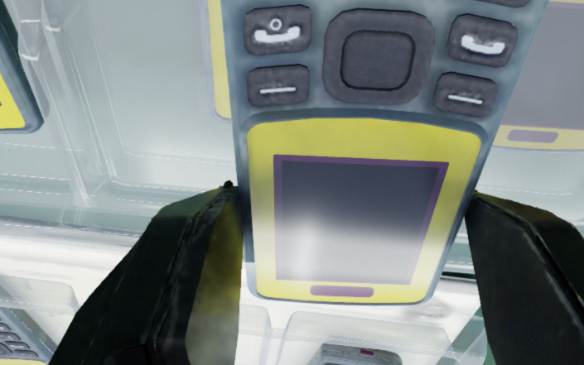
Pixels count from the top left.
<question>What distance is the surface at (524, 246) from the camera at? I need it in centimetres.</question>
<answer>7.1</answer>
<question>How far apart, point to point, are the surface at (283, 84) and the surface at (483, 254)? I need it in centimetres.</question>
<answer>5.1</answer>
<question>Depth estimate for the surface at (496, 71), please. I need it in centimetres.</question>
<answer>7.4</answer>
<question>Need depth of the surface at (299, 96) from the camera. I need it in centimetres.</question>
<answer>7.8</answer>
